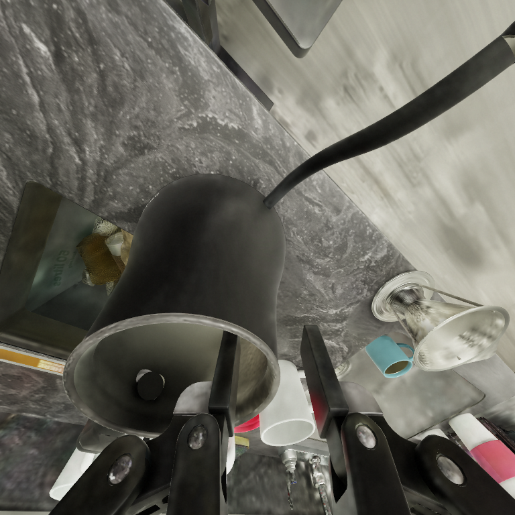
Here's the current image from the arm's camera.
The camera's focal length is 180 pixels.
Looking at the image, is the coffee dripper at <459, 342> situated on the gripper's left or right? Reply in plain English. Measured against the claw, the coffee dripper at <459, 342> lies right.
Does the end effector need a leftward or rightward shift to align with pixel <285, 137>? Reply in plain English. The lateral correction needed for pixel <285, 137> is to the right.
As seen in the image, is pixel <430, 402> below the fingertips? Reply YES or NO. YES.
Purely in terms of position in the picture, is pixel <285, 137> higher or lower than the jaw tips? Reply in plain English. Pixel <285, 137> is higher in the picture.
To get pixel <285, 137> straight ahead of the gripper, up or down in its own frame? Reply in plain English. In the gripper's own frame, the vertical direction toward pixel <285, 137> is up.
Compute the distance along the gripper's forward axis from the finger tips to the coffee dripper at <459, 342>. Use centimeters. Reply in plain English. The axial distance from the jaws to the coffee dripper at <459, 342> is 9.4cm.
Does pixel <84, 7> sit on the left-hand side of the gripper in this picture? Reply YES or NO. YES.
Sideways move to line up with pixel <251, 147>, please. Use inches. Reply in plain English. The lateral shift required before the jaws line up with pixel <251, 147> is 0.5in left.
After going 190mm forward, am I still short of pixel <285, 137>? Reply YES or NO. NO.
